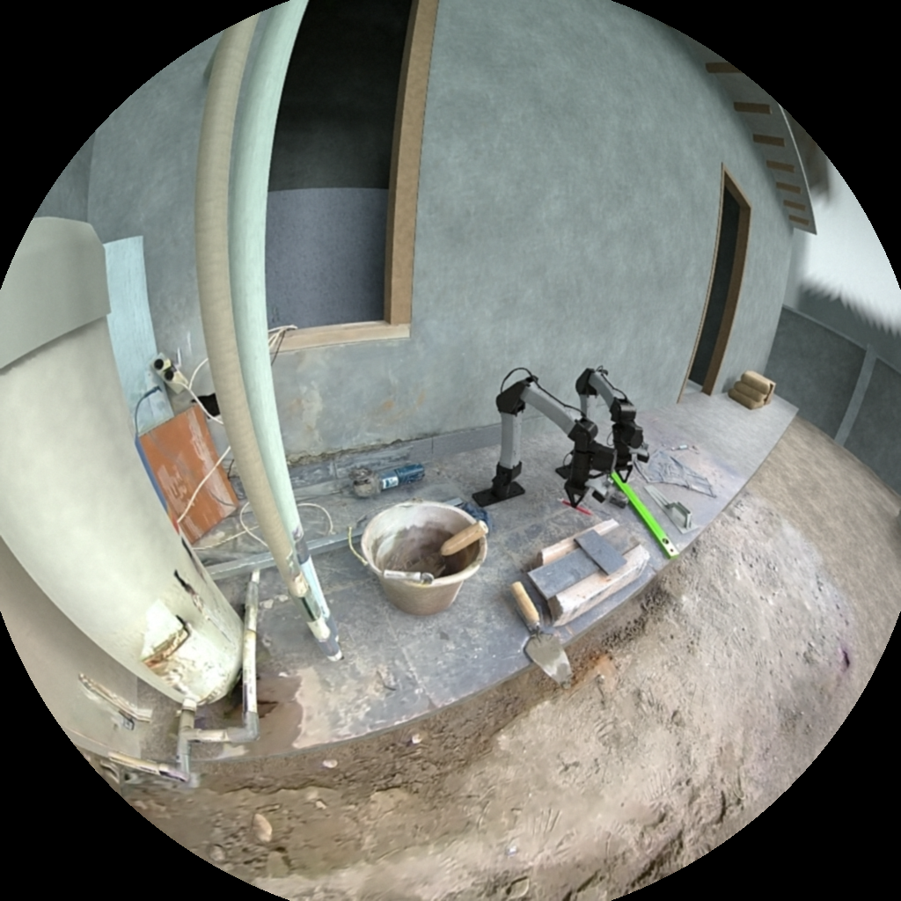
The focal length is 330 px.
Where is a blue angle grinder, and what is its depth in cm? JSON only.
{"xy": [369, 483], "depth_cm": 109.4}
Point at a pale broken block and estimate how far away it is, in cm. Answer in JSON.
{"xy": [597, 586], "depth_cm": 76.6}
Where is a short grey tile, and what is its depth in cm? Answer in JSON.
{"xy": [589, 546], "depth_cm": 86.4}
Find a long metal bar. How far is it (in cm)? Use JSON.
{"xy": [245, 566], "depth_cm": 72.3}
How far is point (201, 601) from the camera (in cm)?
45.8
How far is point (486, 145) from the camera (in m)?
0.768
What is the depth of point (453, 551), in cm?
75.8
